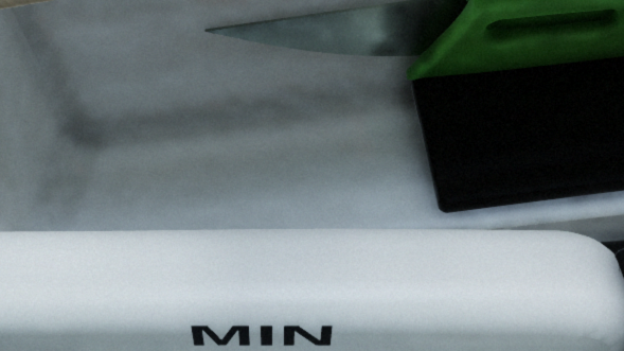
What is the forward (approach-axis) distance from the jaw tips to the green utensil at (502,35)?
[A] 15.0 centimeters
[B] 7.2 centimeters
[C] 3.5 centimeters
B
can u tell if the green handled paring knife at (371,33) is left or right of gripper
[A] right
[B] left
A
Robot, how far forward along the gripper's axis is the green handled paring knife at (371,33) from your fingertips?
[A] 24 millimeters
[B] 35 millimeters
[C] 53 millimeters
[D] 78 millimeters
D
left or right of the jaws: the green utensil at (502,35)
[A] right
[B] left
A
